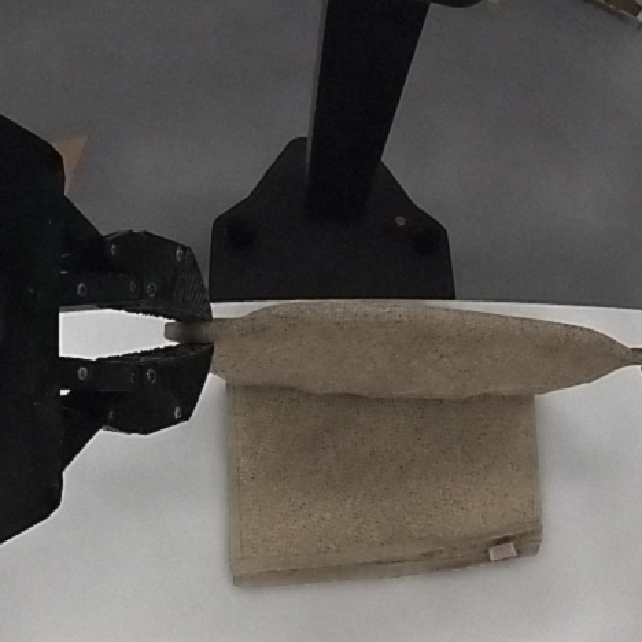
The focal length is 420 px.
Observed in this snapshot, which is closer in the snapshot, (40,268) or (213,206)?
(40,268)

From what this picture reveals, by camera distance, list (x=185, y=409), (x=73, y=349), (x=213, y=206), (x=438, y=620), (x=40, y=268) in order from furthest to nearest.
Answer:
1. (x=213, y=206)
2. (x=73, y=349)
3. (x=438, y=620)
4. (x=185, y=409)
5. (x=40, y=268)

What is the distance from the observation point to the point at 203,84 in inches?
64.65

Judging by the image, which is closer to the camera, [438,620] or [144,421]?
[144,421]

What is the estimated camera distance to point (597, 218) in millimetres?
1591

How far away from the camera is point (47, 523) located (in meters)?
0.337

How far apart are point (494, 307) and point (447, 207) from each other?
1.136 metres

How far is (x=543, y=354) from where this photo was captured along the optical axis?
0.258 m

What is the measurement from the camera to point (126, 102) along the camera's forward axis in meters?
1.583

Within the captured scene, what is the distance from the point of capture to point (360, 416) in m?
0.383

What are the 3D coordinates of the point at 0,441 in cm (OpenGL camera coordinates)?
(-5.9, -2.0, -5.8)

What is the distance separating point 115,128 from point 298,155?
0.985 m

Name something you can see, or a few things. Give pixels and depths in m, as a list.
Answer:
- brown towel (312, 464): 0.367 m

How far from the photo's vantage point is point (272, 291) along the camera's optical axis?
37.65 inches

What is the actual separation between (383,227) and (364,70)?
48.2cm

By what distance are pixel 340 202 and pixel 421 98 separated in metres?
1.153

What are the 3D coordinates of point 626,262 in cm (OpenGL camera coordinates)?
(137.8, 30.7, -152.5)

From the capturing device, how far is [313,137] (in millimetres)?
772
